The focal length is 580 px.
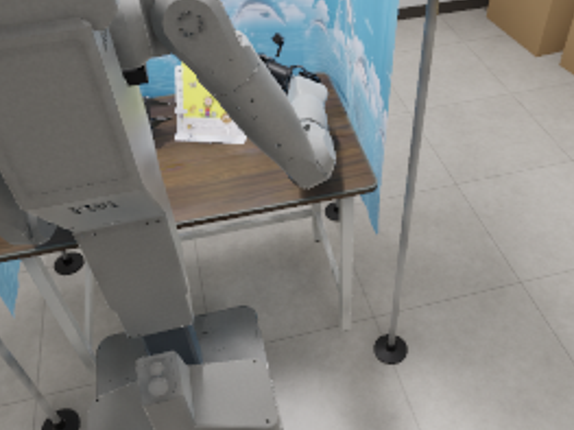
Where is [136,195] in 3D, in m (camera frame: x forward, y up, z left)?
(0.958, 0.033, 0.243)

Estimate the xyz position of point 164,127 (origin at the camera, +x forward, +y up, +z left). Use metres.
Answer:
(1.778, 0.266, 0.366)

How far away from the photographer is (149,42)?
3.187ft

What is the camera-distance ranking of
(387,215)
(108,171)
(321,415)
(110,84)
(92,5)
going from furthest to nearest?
(387,215), (321,415), (108,171), (110,84), (92,5)

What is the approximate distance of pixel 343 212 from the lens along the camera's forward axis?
1.65 meters

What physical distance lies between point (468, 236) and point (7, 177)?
1.92 metres

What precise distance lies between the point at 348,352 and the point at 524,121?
166.5cm

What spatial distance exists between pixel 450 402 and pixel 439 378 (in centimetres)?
9.1

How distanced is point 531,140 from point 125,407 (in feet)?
7.43

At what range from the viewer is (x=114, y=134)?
2.769ft

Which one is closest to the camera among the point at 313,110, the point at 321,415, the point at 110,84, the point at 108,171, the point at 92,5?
the point at 92,5

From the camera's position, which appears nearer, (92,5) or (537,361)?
(92,5)

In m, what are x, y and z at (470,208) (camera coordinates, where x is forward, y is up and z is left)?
(2.489, 0.031, -0.811)

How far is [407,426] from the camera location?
1.81 metres

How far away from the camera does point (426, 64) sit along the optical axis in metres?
1.21

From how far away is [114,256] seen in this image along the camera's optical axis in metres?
1.24

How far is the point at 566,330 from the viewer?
2.02 meters

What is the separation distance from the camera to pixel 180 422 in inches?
52.21

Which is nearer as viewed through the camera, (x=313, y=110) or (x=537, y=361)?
(x=313, y=110)

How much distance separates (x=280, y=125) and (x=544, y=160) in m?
2.01

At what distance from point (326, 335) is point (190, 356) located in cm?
63.8

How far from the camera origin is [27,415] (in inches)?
76.25

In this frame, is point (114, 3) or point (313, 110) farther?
point (313, 110)
